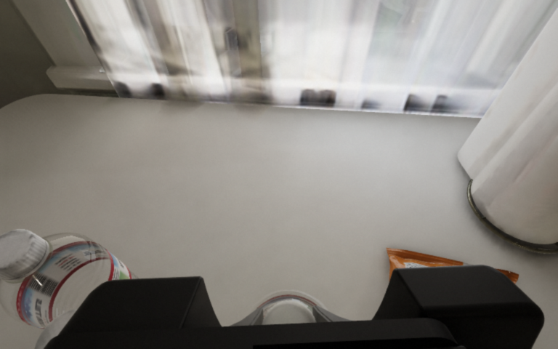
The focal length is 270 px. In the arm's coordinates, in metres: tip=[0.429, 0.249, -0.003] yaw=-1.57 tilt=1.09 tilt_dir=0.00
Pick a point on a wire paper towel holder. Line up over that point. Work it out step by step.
Wire paper towel holder: pixel (520, 246)
Spot straight below the gripper: (285, 315)
Gap right in the image ≈ 0.306 m
Gap up in the image ≈ 0.103 m
Image right, in the arm's axes = (cos(yaw), sin(yaw)) = (cos(-1.57), sin(-1.57)) = (0.001, -1.000)
Image up, in the arm's axes = (-sin(yaw), cos(yaw)) = (1.000, 0.001)
Move = gap right × image right + gap up × image up = 0.306 × (0.001, -1.000) + 0.103 × (1.000, 0.001) = (0.103, -0.306) m
Target = tip + move = (0.429, 0.249) + (0.103, -0.306) = (0.532, -0.057) m
Length of the move = √(0.103² + (-0.306)²) = 0.323 m
Lined up already (within 0.02 m)? 0.323 ≥ 0.02, so no
